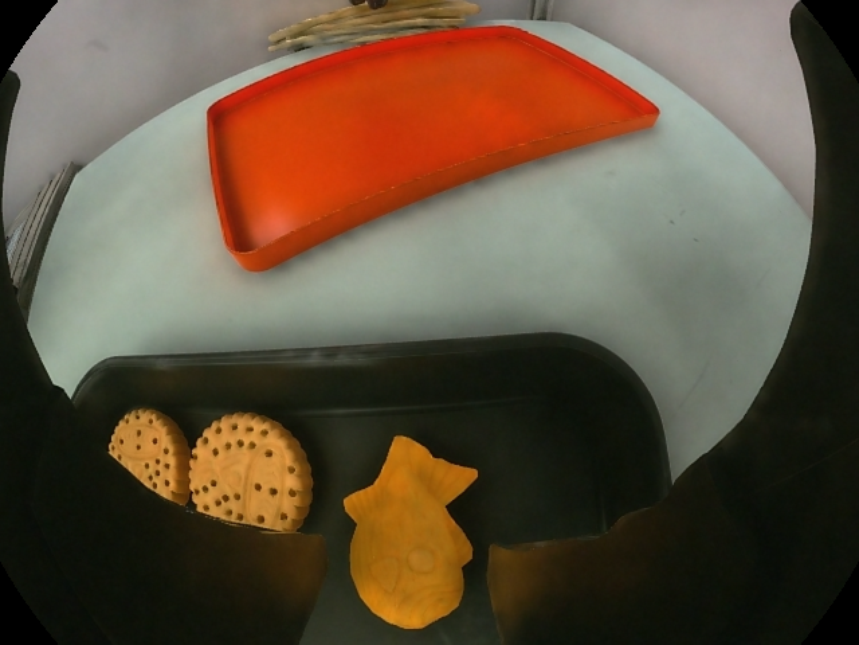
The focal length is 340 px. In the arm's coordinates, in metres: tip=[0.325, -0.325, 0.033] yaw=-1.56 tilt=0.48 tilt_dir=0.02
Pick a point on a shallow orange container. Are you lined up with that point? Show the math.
Shallow orange container: at (443, 128)
Where the gripper would land: (409, 534)
Error right in the picture ≈ 0.014 m
Error up in the picture ≈ 0.210 m
Picture right, in the arm's axes = (cos(yaw), sin(yaw)) = (cos(-1.56), sin(-1.56)) = (0.011, -1.000)
Picture up, in the arm's axes = (-sin(yaw), cos(yaw)) = (1.000, 0.011)
Move = error right × picture right + error up × picture up = 0.014 × (0.011, -1.000) + 0.210 × (1.000, 0.011) = (0.210, -0.012) m
New position = tip + move = (0.325, -0.325) + (0.210, -0.012) = (0.535, -0.337) m
Length of the move = √(0.210² + (-0.012)²) = 0.210 m
Lined up (within 0.02 m)? 0.210 ≥ 0.02, so no
